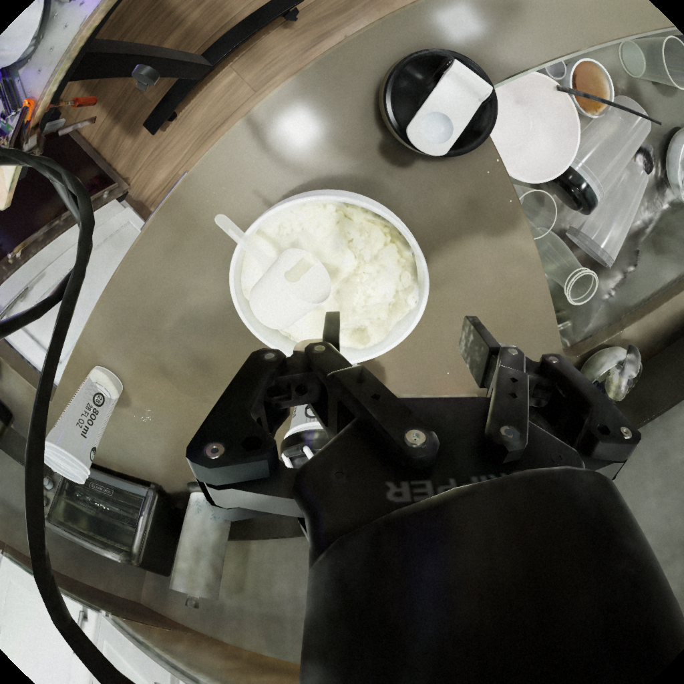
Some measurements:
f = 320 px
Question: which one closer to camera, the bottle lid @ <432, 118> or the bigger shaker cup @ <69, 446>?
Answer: The nearer one is the bottle lid.

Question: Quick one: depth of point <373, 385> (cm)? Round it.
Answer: Depth: 9 centimeters.

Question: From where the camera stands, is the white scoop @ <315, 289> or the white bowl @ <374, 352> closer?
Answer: Going with the white scoop.

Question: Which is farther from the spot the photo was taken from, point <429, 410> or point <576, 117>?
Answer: Point <576, 117> lies farther out.

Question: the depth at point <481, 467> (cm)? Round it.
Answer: It's 7 centimeters away.

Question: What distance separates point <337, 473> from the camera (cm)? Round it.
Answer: I'd estimate 7 centimeters.

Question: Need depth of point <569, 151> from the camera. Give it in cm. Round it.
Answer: Roughly 29 centimeters.

